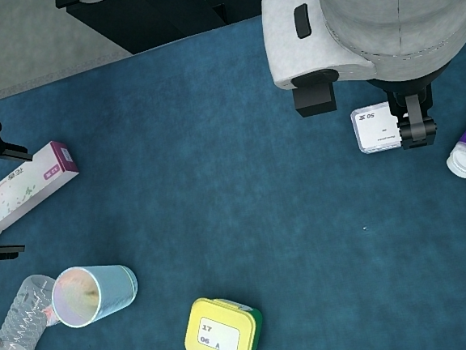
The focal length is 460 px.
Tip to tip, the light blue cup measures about 11.6cm.
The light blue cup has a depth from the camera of 65.9cm.
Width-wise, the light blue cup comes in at 7.3cm.
